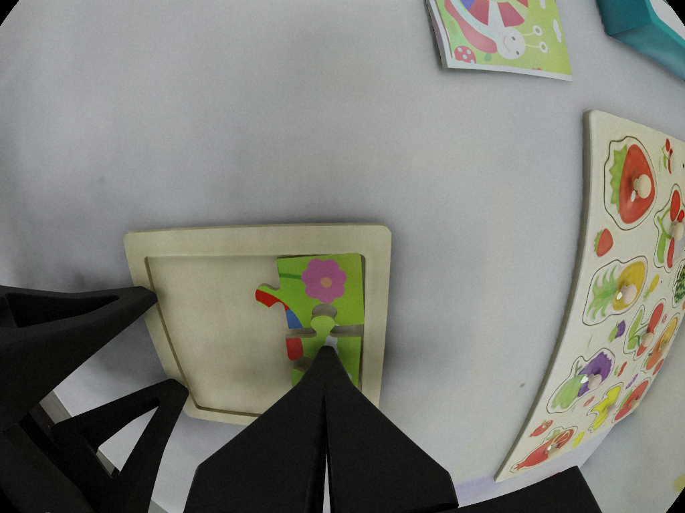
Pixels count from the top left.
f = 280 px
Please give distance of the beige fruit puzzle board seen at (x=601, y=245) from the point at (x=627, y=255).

3.1 centimetres.

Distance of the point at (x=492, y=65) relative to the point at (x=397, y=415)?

16.5 centimetres.

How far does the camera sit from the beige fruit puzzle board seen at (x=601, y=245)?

9.6 centimetres.

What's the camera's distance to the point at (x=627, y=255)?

9.9 centimetres.

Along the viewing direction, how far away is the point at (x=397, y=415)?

13.3 centimetres.

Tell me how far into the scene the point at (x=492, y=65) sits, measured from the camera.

7.6 centimetres.

